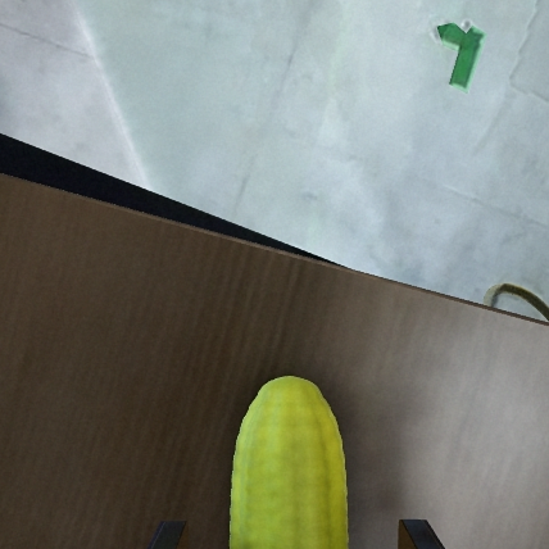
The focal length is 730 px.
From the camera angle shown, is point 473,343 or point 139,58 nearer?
point 473,343

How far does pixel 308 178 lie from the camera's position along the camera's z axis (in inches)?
36.38

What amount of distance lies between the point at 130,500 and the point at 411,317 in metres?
0.10

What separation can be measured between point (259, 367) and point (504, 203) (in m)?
0.77

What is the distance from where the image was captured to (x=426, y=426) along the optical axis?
217 millimetres

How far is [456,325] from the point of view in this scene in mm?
218

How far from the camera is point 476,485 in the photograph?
0.711ft

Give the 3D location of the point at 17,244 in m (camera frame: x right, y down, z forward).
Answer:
(-0.077, -0.009, 0.219)

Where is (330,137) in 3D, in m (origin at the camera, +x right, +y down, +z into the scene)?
(0.070, -0.172, 0.926)

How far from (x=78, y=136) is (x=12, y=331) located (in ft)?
2.47

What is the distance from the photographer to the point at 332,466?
0.19 m

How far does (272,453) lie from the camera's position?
0.19 metres

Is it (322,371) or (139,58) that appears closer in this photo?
(322,371)

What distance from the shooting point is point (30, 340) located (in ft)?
0.72

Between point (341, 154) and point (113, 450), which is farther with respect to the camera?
point (341, 154)

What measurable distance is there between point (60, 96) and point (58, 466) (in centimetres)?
79.2

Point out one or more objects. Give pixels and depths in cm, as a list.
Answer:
- yellow corn [290, 512]: 18.5 cm

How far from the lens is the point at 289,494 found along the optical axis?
185 mm
